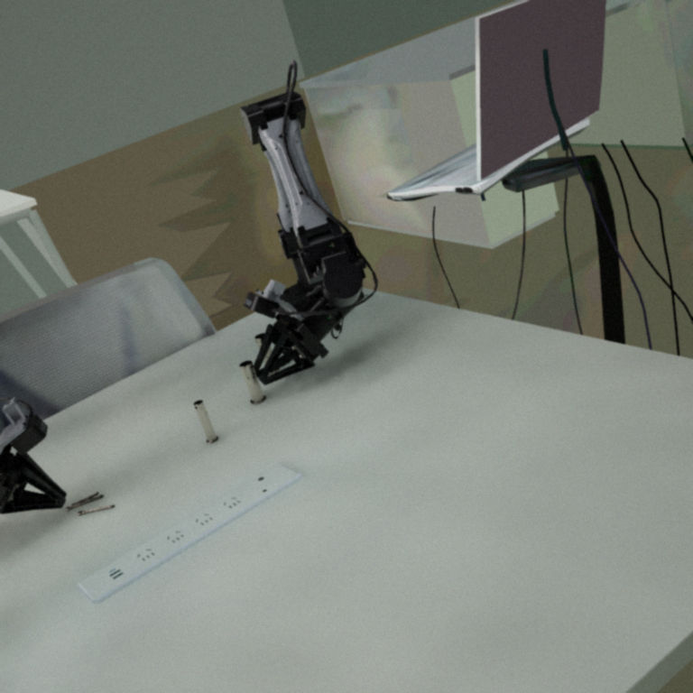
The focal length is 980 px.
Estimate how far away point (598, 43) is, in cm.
168.0
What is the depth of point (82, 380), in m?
1.798
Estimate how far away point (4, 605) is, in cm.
116.9
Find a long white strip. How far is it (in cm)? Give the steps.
Position in the image: (169, 540)
Edges: (85, 594), (294, 469)
Apparent size = sqrt((294 - 85)^2 + (594 - 469)^2) = 244 px
Actual size ≈ 29.4 cm
Distance = focal length * actual size / apparent size = 980 * 29.4 / 244 = 118.1 cm
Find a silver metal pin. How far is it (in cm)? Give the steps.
Position in the image: (254, 389)
Edges: (246, 361), (259, 403)
Apparent size = sqrt((259 - 246)^2 + (403 - 361)^2) = 44 px
Actual size ≈ 6.8 cm
Distance = focal length * actual size / apparent size = 980 * 6.8 / 44 = 151.5 cm
